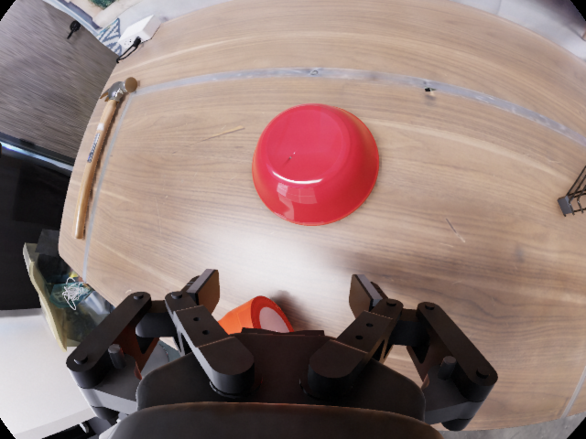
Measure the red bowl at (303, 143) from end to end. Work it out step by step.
Physical size ≈ 14.8 cm
Endpoints: (252, 164), (378, 164)
Size in the image = 378 - 252 = 126 px
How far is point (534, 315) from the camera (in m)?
0.193
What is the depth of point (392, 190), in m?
0.271
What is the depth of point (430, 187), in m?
0.258
